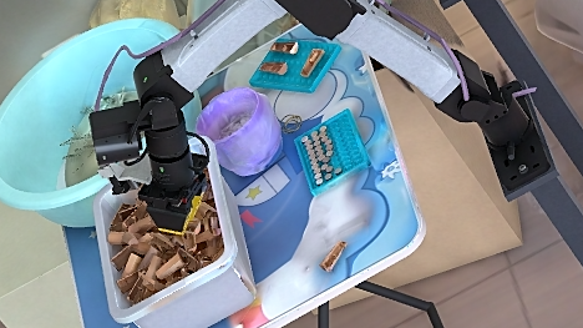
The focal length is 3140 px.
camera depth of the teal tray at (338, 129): 4.57 m
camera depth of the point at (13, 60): 5.55 m
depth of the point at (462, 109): 4.25 m
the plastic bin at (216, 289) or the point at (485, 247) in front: the plastic bin at (216, 289)
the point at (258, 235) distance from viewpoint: 4.51 m
